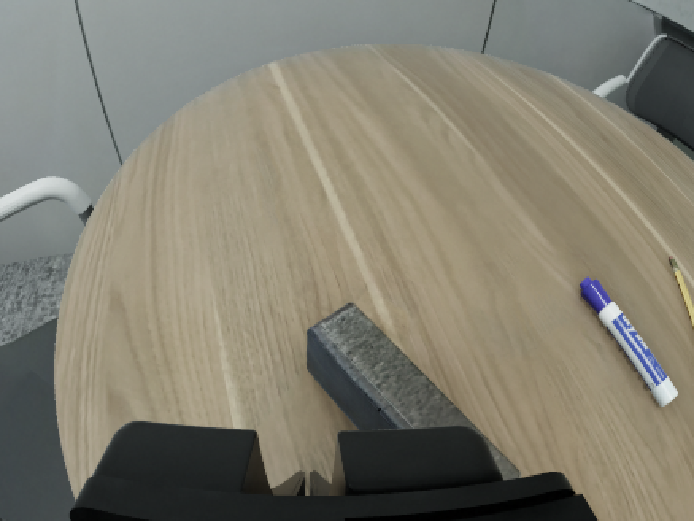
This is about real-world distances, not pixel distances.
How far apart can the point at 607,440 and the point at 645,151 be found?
1.620 ft

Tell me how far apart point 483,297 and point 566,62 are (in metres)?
1.139

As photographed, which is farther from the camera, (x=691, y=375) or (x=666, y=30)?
(x=666, y=30)

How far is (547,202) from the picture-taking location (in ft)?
1.187

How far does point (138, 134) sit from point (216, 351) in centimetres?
92.9

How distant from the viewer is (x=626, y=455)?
20.2 centimetres

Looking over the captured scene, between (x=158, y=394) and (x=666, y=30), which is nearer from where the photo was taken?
(x=158, y=394)

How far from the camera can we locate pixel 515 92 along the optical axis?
53.3 centimetres

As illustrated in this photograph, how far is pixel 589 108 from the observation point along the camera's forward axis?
0.549 meters

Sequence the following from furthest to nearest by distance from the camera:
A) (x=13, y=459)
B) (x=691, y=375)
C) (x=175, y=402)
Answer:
(x=13, y=459) → (x=691, y=375) → (x=175, y=402)

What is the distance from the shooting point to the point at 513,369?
0.797ft

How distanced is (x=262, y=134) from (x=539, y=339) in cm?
32.1

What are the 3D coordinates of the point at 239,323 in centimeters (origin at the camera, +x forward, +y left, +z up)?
(25.0, 7.0, -4.1)

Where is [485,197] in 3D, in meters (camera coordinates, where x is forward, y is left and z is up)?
(0.355, -0.129, 0.059)

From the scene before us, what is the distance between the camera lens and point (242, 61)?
2.819 feet

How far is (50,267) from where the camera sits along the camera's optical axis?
43.91 inches

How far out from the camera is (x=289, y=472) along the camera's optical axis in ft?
0.630

